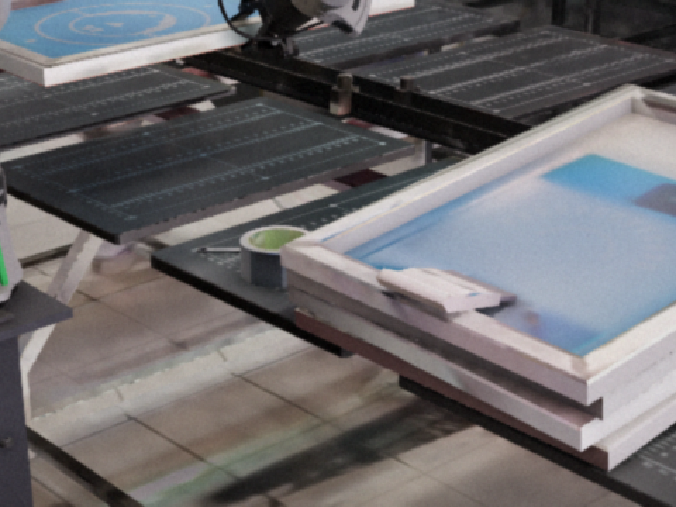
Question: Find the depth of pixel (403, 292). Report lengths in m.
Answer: 1.63

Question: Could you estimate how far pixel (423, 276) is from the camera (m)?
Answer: 1.66

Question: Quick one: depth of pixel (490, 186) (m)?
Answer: 1.95

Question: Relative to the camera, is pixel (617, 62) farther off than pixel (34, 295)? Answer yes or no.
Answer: Yes.

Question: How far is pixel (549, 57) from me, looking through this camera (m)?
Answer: 3.01

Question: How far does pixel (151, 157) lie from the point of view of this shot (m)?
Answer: 2.44

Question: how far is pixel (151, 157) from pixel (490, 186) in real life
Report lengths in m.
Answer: 0.70

